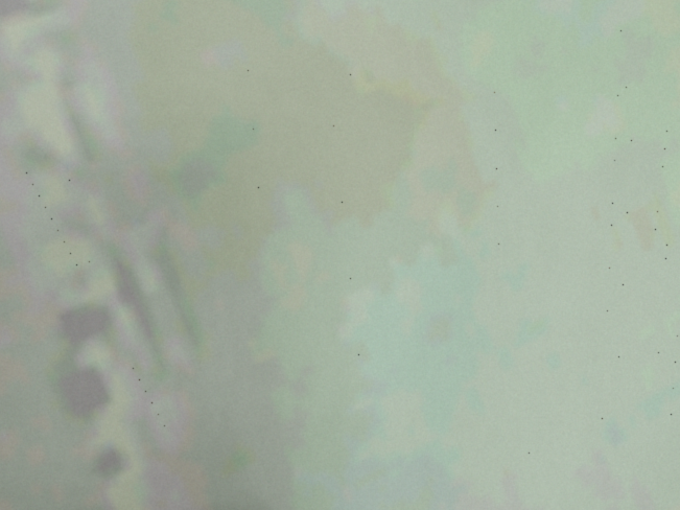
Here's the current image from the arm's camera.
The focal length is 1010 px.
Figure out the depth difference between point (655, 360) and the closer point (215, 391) Roughly 1.2 inches.
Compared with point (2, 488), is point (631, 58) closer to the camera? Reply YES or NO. NO.
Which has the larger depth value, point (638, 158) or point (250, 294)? Point (638, 158).
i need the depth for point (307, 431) Roughly 7.2 inches.
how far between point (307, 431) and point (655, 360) Roughly 3.0 inches.
